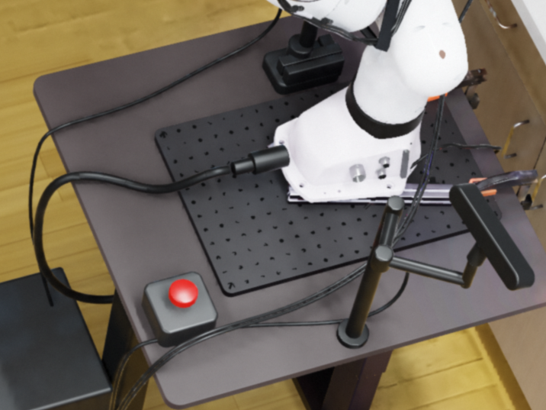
distant one of the point at (x=44, y=305), the point at (x=200, y=11)	point at (x=200, y=11)
estimated depth of the point at (x=409, y=89) (meters)	4.1
the point at (x=414, y=319) depth estimate (meters)	4.3
depth to the point at (x=229, y=344) (meters)	4.2
